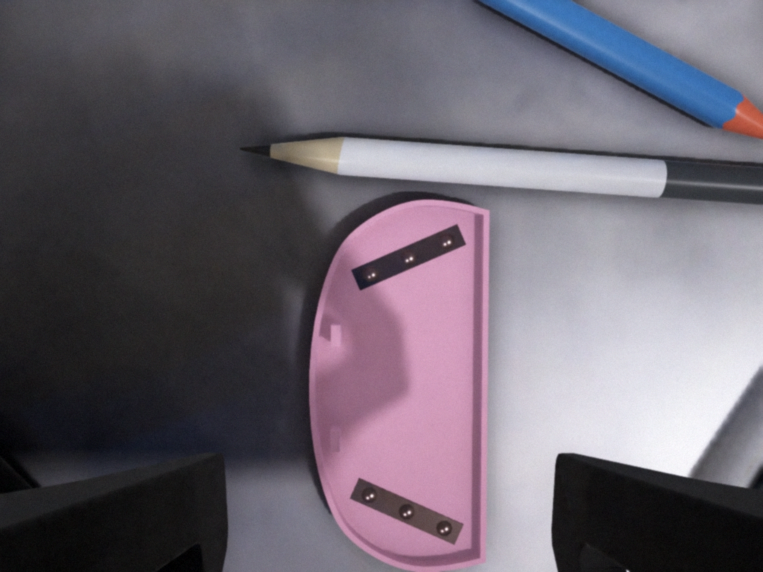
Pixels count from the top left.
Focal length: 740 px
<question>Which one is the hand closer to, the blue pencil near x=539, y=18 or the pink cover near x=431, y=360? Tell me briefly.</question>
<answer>The nearer one: the pink cover.</answer>
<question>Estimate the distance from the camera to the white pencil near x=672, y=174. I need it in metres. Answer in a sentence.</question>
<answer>Its depth is about 0.140 meters.</answer>
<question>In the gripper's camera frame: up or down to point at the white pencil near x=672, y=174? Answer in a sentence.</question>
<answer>That's a move up.</answer>
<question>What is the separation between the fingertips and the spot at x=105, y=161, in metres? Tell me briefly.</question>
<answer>Around 0.088 meters to the spot at x=105, y=161.</answer>
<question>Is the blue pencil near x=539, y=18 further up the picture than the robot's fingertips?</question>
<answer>Yes.</answer>
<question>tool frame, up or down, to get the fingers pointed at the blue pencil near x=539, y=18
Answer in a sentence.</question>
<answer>It's up in the gripper's frame.</answer>
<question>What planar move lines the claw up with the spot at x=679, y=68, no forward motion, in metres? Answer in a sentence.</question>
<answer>Shift it 0.055 meters right and 0.061 meters up.</answer>
